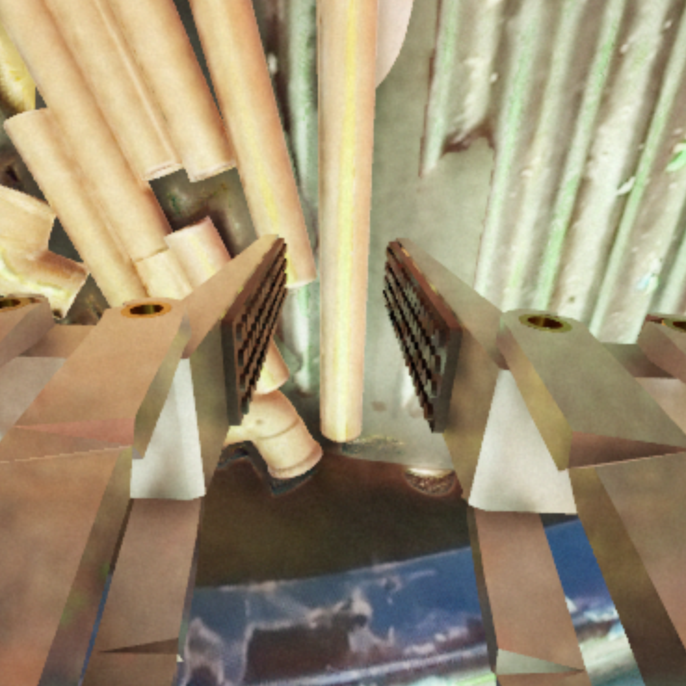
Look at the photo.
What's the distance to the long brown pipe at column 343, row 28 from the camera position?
From the viewpoint of this photo, the long brown pipe at column 343, row 28 is 12.0cm away.
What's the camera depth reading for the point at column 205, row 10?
Seen from the camera, the point at column 205, row 10 lies at a depth of 11.7cm.
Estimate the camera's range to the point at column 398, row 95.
In this image, the depth of the point at column 398, row 95 is roughly 14.3cm.
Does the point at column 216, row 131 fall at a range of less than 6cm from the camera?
nope
